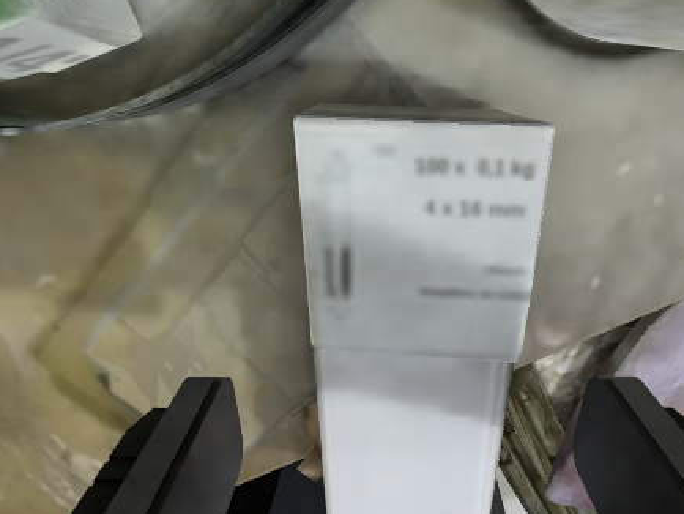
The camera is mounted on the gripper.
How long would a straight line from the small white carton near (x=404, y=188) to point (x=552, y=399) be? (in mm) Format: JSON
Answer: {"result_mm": 180}
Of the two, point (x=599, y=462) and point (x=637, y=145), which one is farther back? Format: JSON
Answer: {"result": "point (x=637, y=145)"}
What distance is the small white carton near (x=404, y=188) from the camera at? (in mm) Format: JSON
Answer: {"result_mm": 72}
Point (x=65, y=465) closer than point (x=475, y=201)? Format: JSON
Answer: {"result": false}
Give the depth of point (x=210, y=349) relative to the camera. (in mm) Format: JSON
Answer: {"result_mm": 126}
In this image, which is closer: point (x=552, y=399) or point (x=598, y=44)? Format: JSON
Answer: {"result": "point (x=598, y=44)"}
